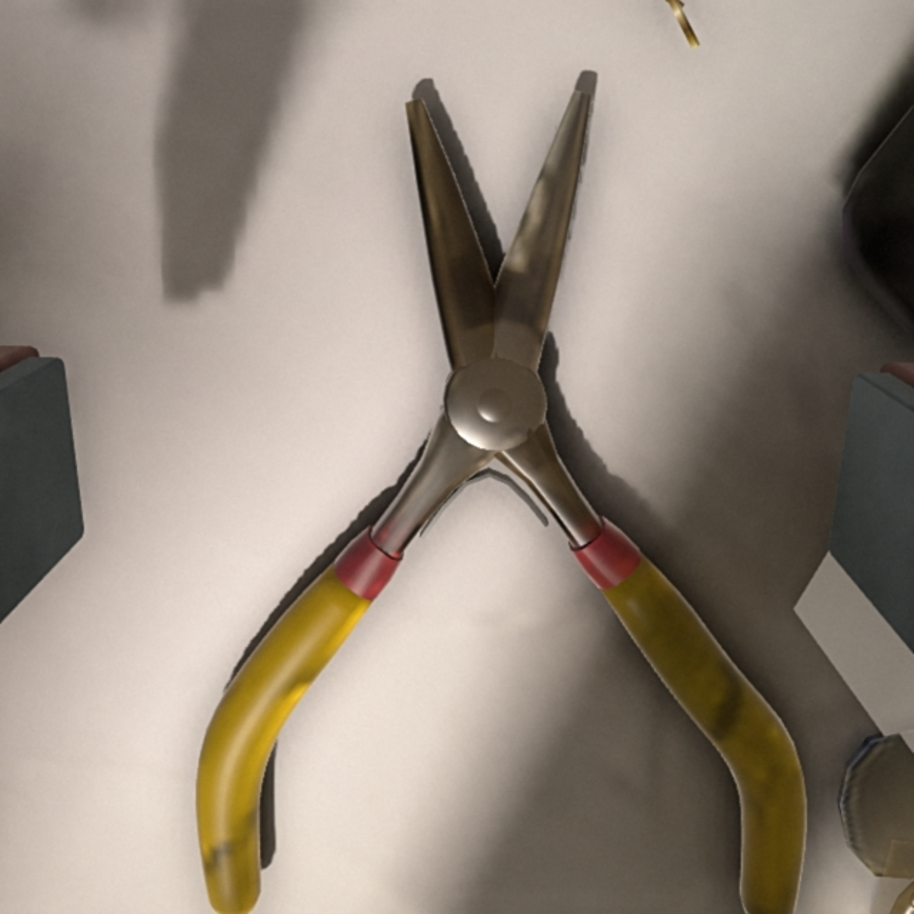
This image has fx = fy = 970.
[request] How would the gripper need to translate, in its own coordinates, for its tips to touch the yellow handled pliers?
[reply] right 0.5 cm, up 0.7 cm, forward 1.3 cm
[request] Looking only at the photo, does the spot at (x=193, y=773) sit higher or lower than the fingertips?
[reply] lower
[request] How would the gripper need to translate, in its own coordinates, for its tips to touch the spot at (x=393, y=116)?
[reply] left 0.8 cm, up 3.3 cm, forward 2.1 cm
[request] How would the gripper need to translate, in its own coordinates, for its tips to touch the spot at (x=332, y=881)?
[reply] left 2.0 cm, down 8.3 cm, forward 1.7 cm
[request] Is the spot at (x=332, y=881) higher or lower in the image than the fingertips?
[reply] lower
